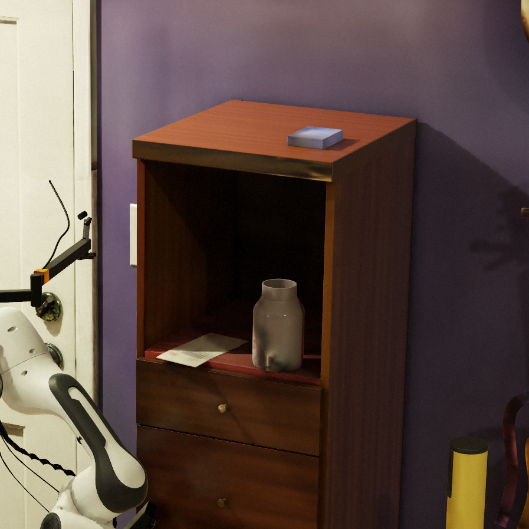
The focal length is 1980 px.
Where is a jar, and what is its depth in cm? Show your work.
Location: (282, 332)
Endpoints: (277, 371), (279, 278)
Span in the image = √((279 - 277)² + (371 - 278)²) = 93 px
Real span ≈ 16.0 cm
Distance from the camera = focal length × real span / span in the image = 1980 × 16.0 / 93 = 340.6 cm
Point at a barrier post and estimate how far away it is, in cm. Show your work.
Location: (472, 463)
Endpoints: (446, 519), (483, 521)
Span in the image = √((483 - 446)² + (521 - 519)²) = 37 px
Real span ≈ 6.3 cm
Distance from the camera = focal length × real span / span in the image = 1980 × 6.3 / 37 = 337.1 cm
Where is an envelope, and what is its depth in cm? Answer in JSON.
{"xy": [210, 344], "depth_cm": 350.9}
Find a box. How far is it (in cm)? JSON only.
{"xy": [327, 136], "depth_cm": 331.5}
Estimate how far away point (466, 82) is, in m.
3.520
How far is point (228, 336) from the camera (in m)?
3.559
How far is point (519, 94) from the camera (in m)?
3.484
